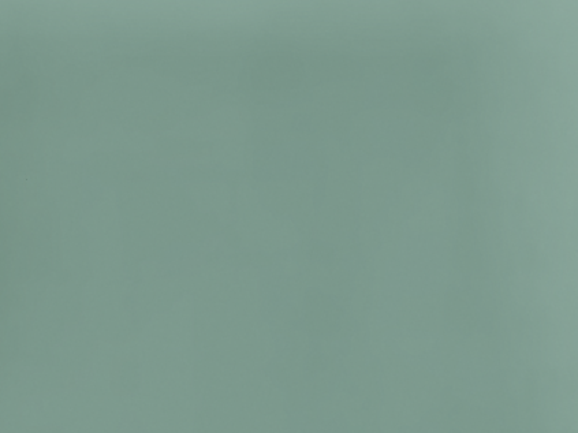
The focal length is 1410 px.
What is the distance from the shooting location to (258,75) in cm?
9.0

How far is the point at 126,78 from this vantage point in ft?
0.293

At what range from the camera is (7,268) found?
79 mm

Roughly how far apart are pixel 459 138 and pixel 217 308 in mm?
20

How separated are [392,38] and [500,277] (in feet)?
0.066

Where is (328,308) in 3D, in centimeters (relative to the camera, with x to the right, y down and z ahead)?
(0.2, 0.5, 7.9)

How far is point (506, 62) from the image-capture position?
0.302ft

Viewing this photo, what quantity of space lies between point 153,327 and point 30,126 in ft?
0.056

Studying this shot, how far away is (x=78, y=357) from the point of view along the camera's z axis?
0.076 meters

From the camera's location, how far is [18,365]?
7.5 cm

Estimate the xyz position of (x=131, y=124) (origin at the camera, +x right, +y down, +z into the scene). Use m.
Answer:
(-0.010, -0.006, 0.087)

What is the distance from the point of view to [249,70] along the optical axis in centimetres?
9.0

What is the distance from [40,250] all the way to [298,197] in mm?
16

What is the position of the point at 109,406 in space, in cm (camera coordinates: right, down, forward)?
(-0.9, 1.0, 7.4)

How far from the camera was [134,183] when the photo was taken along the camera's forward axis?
0.084 m

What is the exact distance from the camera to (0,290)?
0.079 meters
